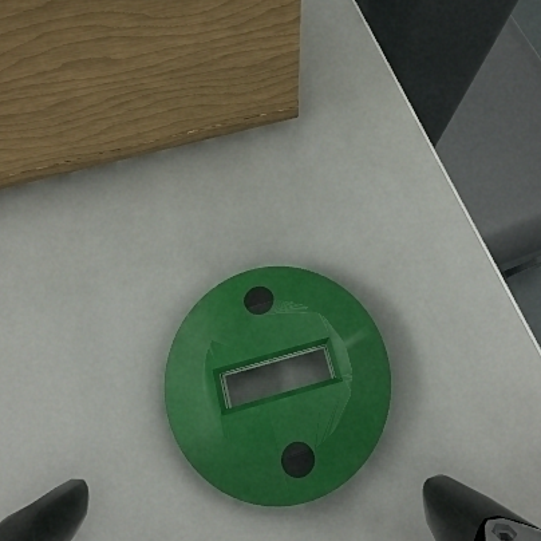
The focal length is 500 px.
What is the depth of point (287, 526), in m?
0.139
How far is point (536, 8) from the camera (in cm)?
113.0
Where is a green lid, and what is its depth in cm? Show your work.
Location: (268, 307)
Edges: (165, 386), (390, 386)
Apparent size = 390 − 165 = 225 px
Physical size ≈ 6.5 cm
Distance from the camera = focal length × physical size / apparent size = 500 × 6.5 / 225 = 14.4 cm
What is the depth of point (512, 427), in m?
0.149
